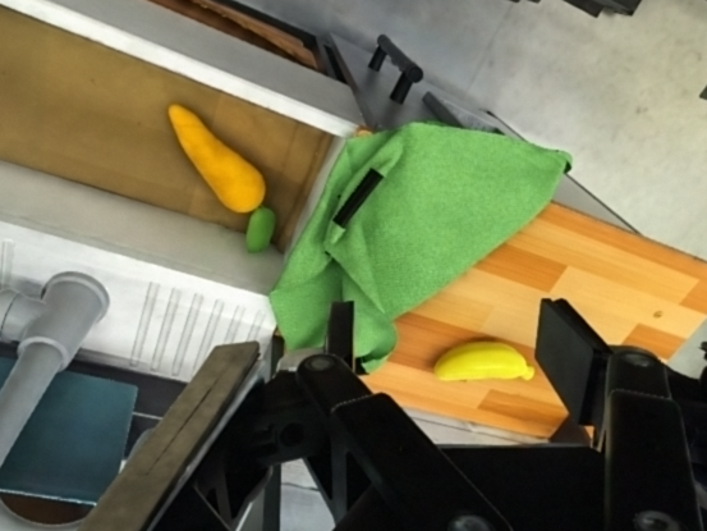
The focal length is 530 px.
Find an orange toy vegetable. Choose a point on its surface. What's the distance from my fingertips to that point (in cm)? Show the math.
Where the fingertips would meet: pixel (444, 319), depth ≈ 17.2 cm
Orange toy vegetable: pixel (194, 138), depth ≈ 44.1 cm
Forward = object depth − fingertip depth = 44.1 − 17.2 = 26.9 cm
Right of the fingertips ≈ -15.8 cm
Down from the fingertips ≈ -13.5 cm
Straight-line distance = √(forward² + right² + down²) = √(26.9² + (-15.8)² + (-13.5)²) = 34.0 cm
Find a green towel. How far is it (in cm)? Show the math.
Location: (408, 210)
Opposite edges: (281, 333), (488, 133)
Apparent size = √((488 − 281)² + (333 − 133)²) = 288 px
Physical size ≈ 23.8 cm
Distance = focal length × physical size ÷ apparent size = 530 × 23.8 ÷ 288 = 43.8 cm
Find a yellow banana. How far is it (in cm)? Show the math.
Location: (508, 364)
Opposite edges: (438, 360), (524, 360)
Apparent size = 524 − 438 = 86 px
Physical size ≈ 7.8 cm
Distance = focal length × physical size ÷ apparent size = 530 × 7.8 ÷ 86 = 48.1 cm
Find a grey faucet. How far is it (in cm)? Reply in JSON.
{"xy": [22, 381], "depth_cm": 33.8}
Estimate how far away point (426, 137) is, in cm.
39.1
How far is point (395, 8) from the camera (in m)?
0.861
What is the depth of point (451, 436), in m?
0.541
